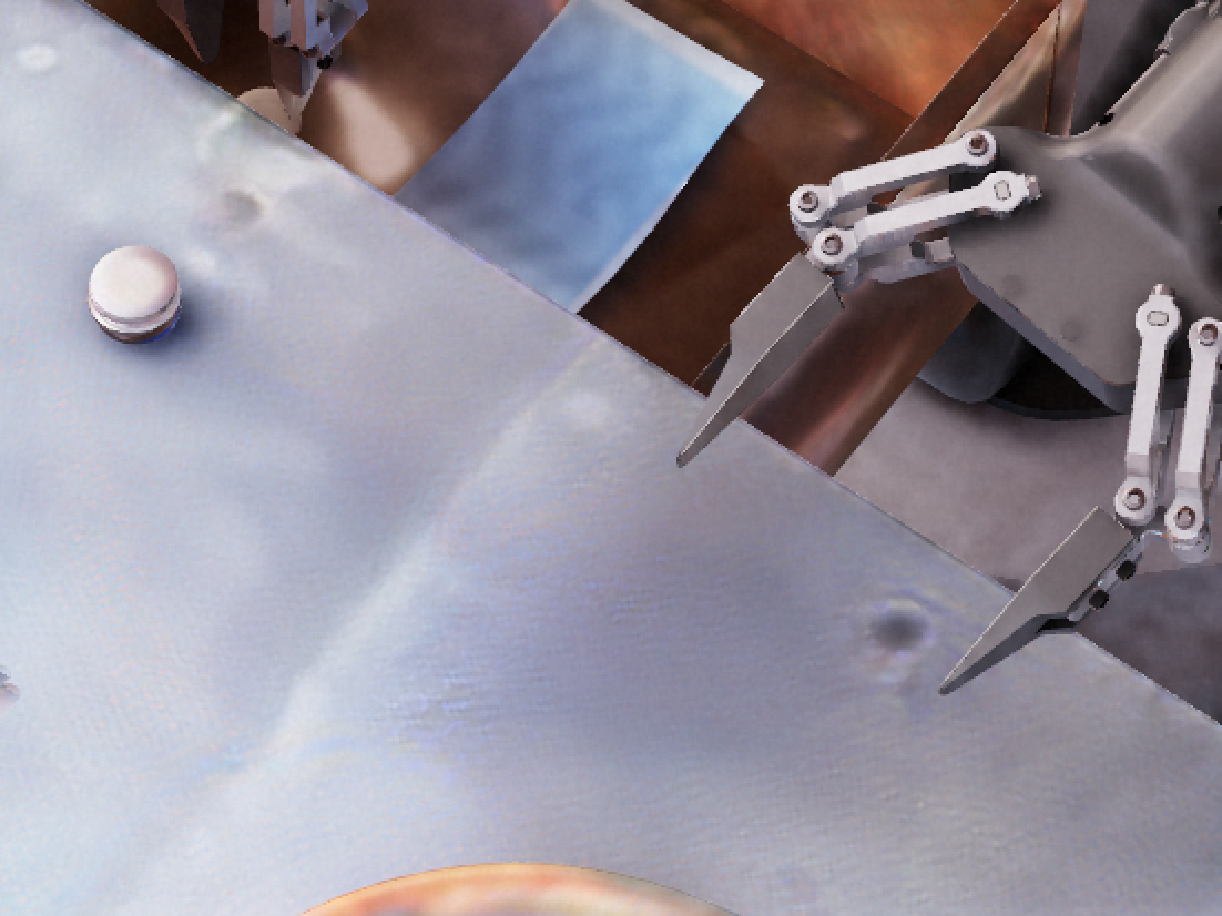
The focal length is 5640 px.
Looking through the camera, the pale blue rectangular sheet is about 1.8 m away.
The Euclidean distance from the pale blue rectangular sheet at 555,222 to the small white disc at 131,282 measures 0.3 m.
